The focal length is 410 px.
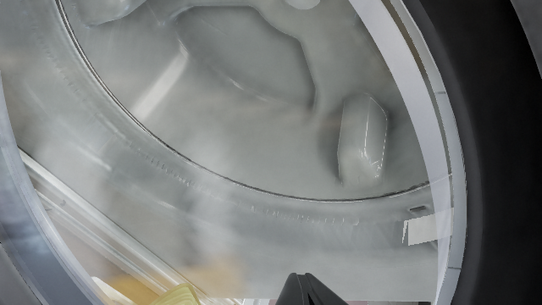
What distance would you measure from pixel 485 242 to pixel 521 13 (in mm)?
45

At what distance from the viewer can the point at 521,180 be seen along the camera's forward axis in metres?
0.075

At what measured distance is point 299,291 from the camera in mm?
83

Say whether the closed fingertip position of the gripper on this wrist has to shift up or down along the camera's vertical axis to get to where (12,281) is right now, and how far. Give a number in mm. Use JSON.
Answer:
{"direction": "down", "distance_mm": 21}

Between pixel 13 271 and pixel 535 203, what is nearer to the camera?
pixel 535 203

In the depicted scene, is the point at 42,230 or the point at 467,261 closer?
the point at 467,261

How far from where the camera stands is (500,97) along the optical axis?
0.072 m

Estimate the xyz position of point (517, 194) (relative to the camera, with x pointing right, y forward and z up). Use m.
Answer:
(0.045, 0.076, -0.008)

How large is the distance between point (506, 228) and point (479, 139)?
0.060 feet

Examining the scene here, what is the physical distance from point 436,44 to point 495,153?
2.3cm

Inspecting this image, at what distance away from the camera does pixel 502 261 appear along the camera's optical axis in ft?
0.268

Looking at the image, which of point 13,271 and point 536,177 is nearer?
point 536,177

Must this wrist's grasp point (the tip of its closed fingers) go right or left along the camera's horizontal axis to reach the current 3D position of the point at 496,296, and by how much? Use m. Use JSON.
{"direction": "right", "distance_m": 0.039}

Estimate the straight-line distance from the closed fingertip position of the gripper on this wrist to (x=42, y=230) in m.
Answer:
0.127

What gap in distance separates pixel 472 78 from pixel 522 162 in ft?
0.057

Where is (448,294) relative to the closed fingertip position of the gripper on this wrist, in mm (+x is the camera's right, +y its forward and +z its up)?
(32, -16, 3)

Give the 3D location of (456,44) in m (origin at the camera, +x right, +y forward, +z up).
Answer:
(0.032, 0.072, 0.019)

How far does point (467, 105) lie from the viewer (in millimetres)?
75

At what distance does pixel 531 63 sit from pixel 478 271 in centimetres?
4.2

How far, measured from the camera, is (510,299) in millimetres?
84

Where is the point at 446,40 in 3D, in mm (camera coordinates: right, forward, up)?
(31, 72, 20)

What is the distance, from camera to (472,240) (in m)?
0.085

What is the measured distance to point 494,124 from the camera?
0.241 feet

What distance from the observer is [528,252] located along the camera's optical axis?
0.079 meters
